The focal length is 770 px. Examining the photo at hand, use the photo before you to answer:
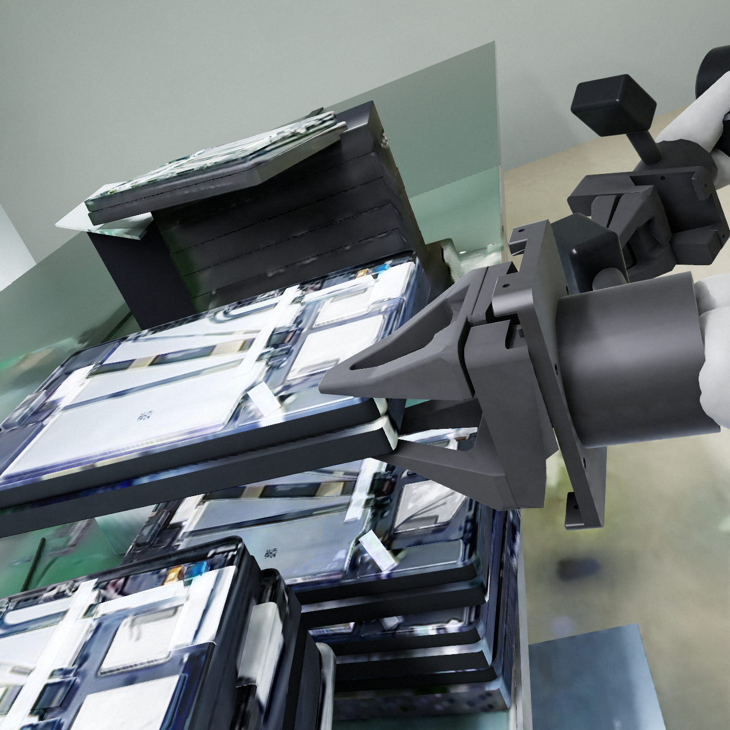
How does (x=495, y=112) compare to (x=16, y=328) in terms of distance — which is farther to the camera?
(x=495, y=112)

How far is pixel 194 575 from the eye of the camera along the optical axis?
0.324 metres

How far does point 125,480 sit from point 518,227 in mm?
204

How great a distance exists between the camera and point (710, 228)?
54.6 centimetres

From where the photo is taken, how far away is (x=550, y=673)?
0.577 m

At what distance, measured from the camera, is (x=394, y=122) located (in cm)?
208.0

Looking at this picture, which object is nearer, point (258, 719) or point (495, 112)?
point (258, 719)

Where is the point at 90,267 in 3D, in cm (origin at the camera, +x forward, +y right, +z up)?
(189.2, -67.6, 24.1)

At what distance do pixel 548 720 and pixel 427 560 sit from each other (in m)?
0.237

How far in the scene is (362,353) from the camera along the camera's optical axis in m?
0.319

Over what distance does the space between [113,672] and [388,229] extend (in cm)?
58.3

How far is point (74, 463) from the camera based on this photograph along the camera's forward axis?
35.6 cm

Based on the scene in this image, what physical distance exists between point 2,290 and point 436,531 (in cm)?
196.0

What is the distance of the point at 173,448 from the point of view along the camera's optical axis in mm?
330

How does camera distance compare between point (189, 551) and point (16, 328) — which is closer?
point (189, 551)

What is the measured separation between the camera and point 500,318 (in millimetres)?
289

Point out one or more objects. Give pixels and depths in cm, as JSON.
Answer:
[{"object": "opened tablet", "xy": [275, 420], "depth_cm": 31.3}]

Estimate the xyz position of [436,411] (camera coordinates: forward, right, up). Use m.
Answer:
(0.328, 0.031, -0.020)
